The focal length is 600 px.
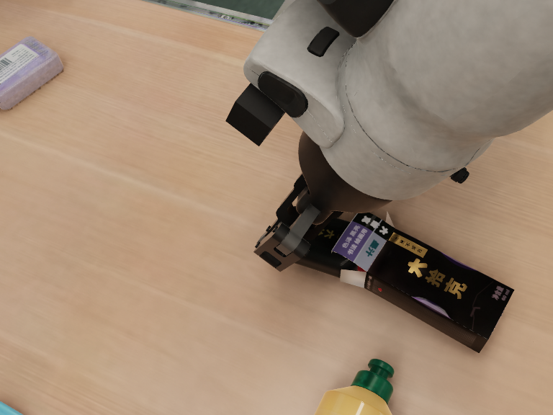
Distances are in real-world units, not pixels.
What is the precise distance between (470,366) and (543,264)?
0.390 feet

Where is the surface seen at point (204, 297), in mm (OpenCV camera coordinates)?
(-63, 80, 535)

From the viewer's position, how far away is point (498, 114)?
0.25 metres

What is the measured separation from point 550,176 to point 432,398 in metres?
0.25

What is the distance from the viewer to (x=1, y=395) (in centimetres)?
50.0

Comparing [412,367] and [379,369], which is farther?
[412,367]

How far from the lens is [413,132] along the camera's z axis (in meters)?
0.28

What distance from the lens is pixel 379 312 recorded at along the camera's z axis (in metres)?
0.52

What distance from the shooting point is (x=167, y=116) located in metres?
0.65

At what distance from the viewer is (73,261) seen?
1.849 ft

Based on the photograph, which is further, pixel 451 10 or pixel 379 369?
pixel 379 369

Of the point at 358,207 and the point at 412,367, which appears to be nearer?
the point at 358,207

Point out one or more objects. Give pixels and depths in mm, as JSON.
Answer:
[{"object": "light purple box", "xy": [26, 70], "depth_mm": 672}, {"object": "black box", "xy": [406, 284], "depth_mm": 493}]

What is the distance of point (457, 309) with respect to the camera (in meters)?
0.48

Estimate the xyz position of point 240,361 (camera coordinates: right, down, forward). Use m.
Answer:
(-0.030, 0.128, 0.502)

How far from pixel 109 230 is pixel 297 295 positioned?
19.4 centimetres

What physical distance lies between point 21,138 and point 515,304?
20.45 inches

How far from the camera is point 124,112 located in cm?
65.9
